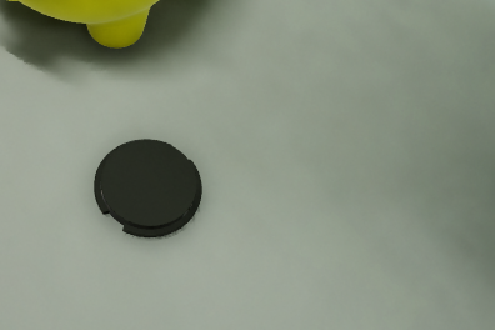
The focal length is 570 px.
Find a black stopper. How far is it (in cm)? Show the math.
Pixel: (124, 179)
Endpoints: (107, 154), (188, 221)
Size in pixels = sqrt((188 - 107)^2 + (221 - 154)^2) = 105 px
Physical size: about 3.3 cm
Depth = focal length * physical size / size in pixels = 570 * 3.3 / 105 = 17.9 cm
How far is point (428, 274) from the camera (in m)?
0.178
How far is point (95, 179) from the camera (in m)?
0.179
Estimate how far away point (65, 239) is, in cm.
17.0
